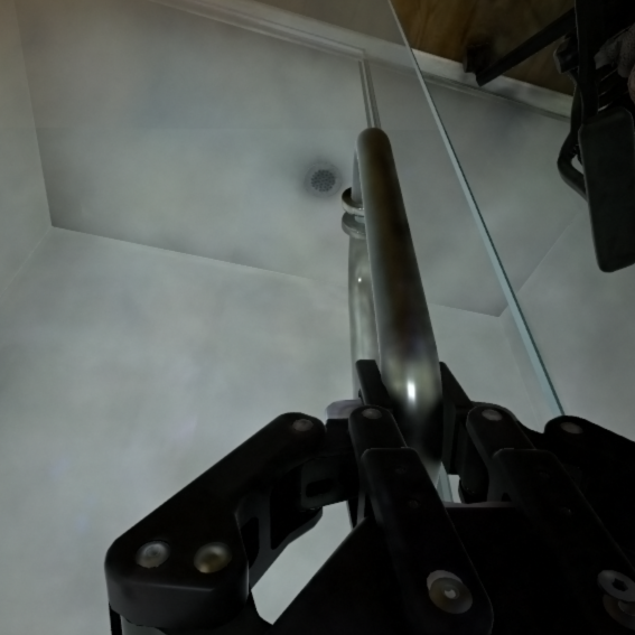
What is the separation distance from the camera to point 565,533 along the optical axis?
7.9cm

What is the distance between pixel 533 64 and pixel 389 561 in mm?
1314

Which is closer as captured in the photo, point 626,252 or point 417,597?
point 417,597

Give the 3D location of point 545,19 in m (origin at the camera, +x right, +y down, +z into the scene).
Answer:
(0.514, -0.670, 1.038)

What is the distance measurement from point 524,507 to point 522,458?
0.01 metres

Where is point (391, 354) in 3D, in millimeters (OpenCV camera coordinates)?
(23, 11, 146)

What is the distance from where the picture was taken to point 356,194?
29.9 centimetres

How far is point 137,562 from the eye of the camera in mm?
76

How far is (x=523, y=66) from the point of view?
1109mm

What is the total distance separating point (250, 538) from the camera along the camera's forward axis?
10.2 cm

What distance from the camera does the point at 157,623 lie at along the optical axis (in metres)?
0.07

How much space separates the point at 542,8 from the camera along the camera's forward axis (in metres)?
1.02

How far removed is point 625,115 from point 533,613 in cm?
56.7

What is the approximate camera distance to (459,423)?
133mm

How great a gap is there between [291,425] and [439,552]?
0.05 metres

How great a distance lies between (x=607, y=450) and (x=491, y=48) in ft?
4.01

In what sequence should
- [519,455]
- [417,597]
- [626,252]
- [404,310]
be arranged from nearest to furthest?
1. [417,597]
2. [519,455]
3. [404,310]
4. [626,252]

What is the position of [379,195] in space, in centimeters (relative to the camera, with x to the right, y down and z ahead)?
(2.7, -5.4, 20.5)

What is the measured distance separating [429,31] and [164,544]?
123.3 centimetres

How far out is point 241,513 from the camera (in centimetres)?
9.3

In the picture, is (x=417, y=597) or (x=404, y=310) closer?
(x=417, y=597)

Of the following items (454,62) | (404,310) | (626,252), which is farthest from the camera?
(454,62)

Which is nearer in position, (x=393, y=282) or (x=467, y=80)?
(x=393, y=282)
